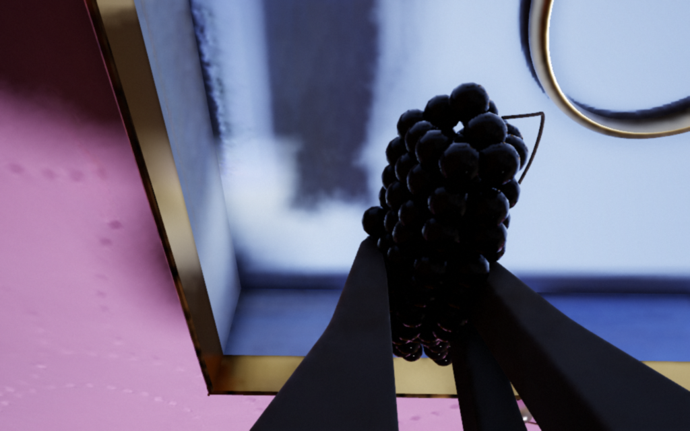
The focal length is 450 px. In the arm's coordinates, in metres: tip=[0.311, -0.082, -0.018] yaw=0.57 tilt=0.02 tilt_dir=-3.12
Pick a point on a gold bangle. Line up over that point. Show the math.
Gold bangle: pixel (537, 21)
Going straight down, the gripper lands at: (396, 161)
Offset right in the image ≈ 0.027 m
Offset up in the image ≈ 0.038 m
Image right, in the arm's axes = (cos(yaw), sin(yaw)) = (cos(0.57), sin(0.57)) = (0.842, 0.540)
Image up, in the arm's axes = (-sin(yaw), cos(yaw)) = (-0.540, 0.842)
Move = offset right × image right + offset up × image up = 0.027 × (0.842, 0.540) + 0.038 × (-0.540, 0.842) = (0.002, 0.047) m
Target = tip + move = (0.311, -0.082) + (0.002, 0.047) = (0.313, -0.035) m
Length of the move = √(0.002² + 0.047²) = 0.047 m
Lined up before moving (within 0.02 m)? 0.047 ≥ 0.02, so no
